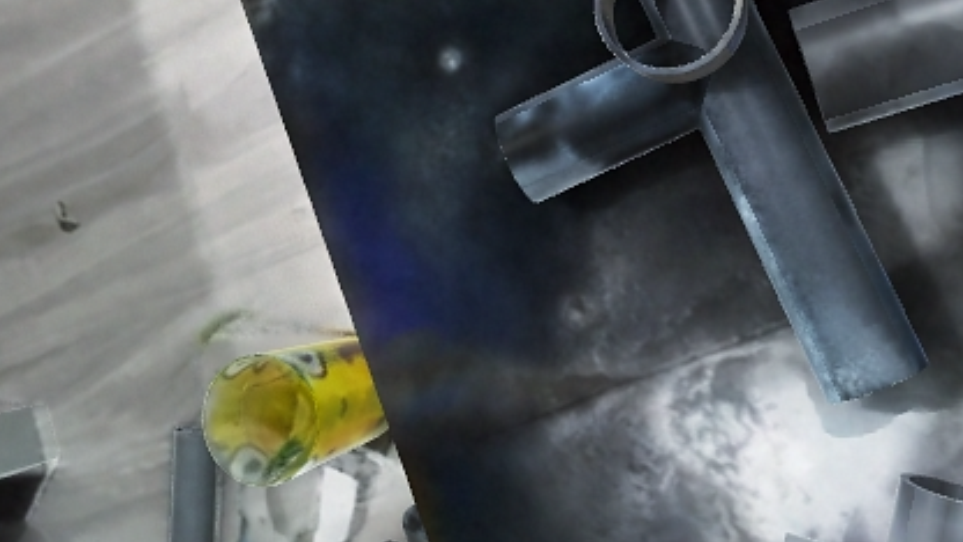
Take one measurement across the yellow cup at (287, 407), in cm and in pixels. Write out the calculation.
Physical size: about 6.2 cm
Edges: (268, 352), (309, 469)
Size in pixels = sqrt((309 - 268)^2 + (469 - 352)^2) = 124 px
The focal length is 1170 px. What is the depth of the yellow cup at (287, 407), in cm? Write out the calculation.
Distance from the camera = focal length * physical size / size in pixels = 1170 * 6.2 / 124 = 58.5 cm
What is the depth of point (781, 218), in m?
0.348
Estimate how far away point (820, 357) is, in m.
0.345
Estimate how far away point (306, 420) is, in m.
0.620
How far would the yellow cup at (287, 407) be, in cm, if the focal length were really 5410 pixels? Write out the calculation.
Distance from the camera = focal length * physical size / size in pixels = 5410 * 6.2 / 124 = 270.5 cm
